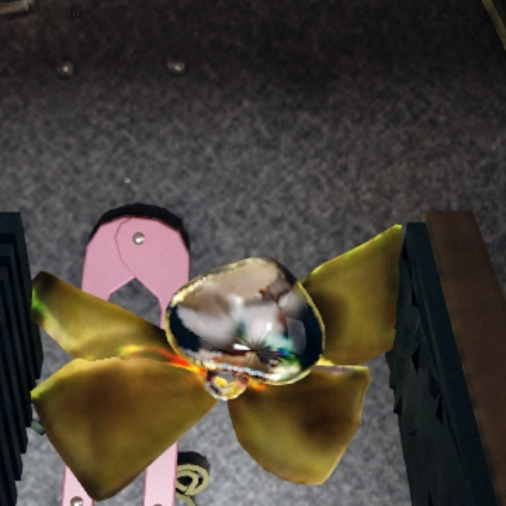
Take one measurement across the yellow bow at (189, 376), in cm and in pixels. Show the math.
Actual size ≈ 4.5 cm
Edges: (30, 397), (389, 350)
Apparent size = √((389 − 30)² + (397 − 350)²) = 362 px
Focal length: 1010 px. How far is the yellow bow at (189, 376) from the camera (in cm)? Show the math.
Distance from the camera = focal length × actual size ÷ apparent size = 1010 × 4.5 ÷ 362 = 12.6 cm
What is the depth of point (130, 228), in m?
0.20
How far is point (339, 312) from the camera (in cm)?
12.5
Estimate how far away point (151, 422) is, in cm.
11.8
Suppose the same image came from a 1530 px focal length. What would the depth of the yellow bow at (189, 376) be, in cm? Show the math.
Distance from the camera = focal length × actual size ÷ apparent size = 1530 × 4.5 ÷ 362 = 19.0 cm
